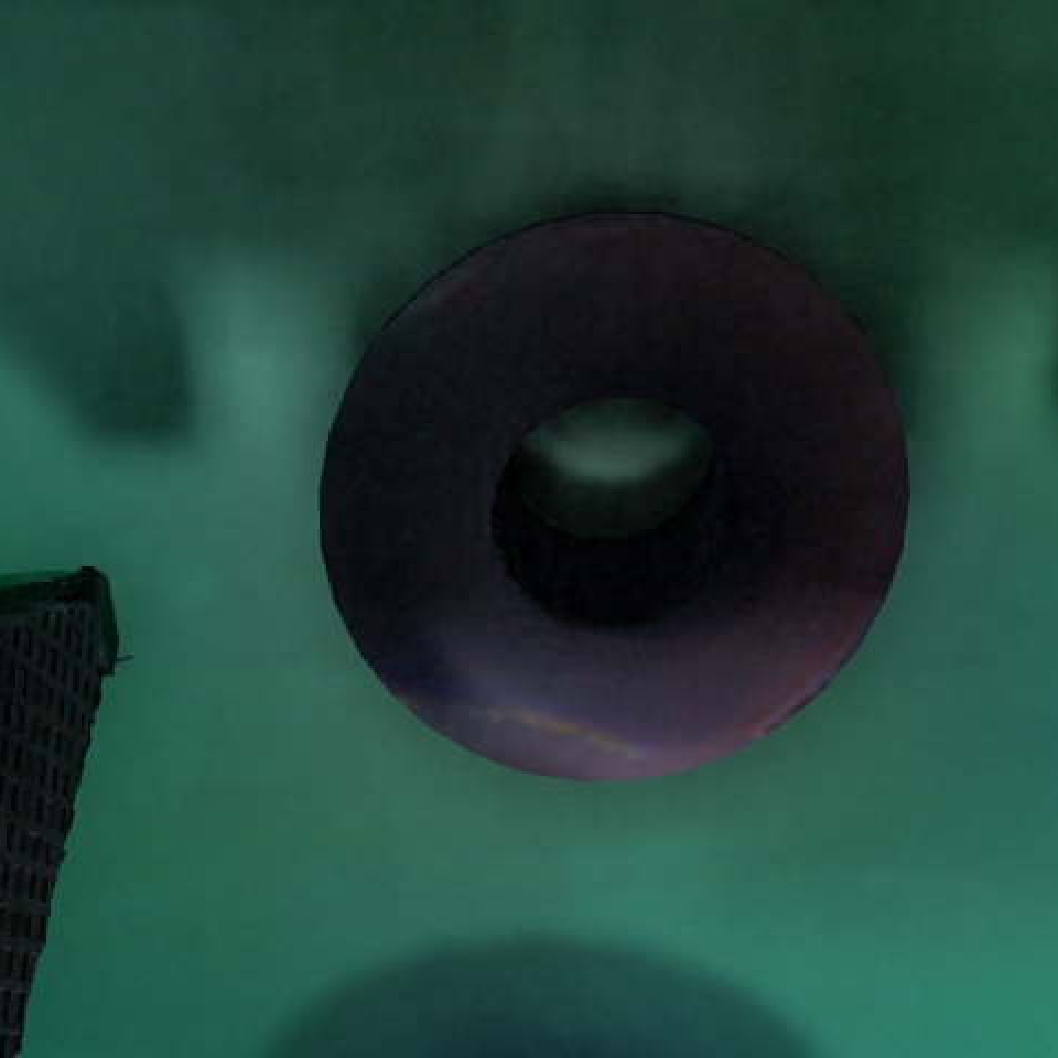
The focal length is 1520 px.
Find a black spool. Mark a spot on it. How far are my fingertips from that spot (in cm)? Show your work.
Where the fingertips would meet: pixel (603, 605), depth: about 7.7 cm
Black spool: pixel (761, 622), depth: about 8.7 cm
Ahead = object depth - fingertip depth = 8.7 - 7.7 = 1.0 cm
Right of the fingertips: about 0.9 cm
Down from the fingertips: about 0.1 cm
Distance = sqrt(ahead^2 + right^2 + down^2) = sqrt(1.0^2 + 0.9^2 + 0.1^2) = 1.3 cm
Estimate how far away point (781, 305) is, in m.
0.080
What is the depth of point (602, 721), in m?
0.089
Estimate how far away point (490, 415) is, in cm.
8.1
